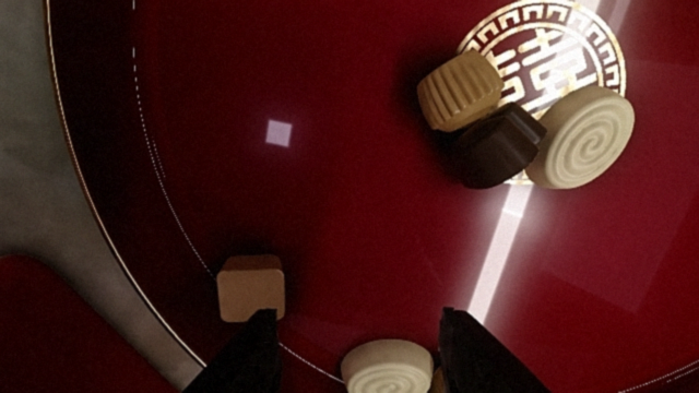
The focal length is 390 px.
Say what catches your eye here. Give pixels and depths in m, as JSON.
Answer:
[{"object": "small chocolate", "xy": [265, 287], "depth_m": 0.144}, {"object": "dark chocolate", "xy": [473, 163], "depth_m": 0.120}, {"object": "white oval chocolate", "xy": [594, 137], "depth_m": 0.127}]

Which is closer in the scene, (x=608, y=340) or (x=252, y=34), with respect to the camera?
(x=252, y=34)

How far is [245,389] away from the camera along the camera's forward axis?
5.8 centimetres

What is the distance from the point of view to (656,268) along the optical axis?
0.154m

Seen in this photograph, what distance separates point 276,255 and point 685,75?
159mm

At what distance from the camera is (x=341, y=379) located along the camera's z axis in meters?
0.173

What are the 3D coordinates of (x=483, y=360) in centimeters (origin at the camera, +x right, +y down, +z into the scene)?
(2.2, 2.7, 6.4)

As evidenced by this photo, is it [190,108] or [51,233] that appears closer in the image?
[190,108]

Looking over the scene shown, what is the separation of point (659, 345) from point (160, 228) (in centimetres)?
20.8

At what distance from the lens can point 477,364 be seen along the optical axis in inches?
2.48

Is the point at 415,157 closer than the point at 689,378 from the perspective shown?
Yes

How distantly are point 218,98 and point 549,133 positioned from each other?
0.376ft

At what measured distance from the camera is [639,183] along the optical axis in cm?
14.5

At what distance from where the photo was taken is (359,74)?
136 mm

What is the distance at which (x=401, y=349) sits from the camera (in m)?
0.162

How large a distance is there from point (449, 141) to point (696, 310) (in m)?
0.126

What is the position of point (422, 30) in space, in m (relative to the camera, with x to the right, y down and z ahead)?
(0.024, -0.056, 0.131)

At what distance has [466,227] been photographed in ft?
0.496
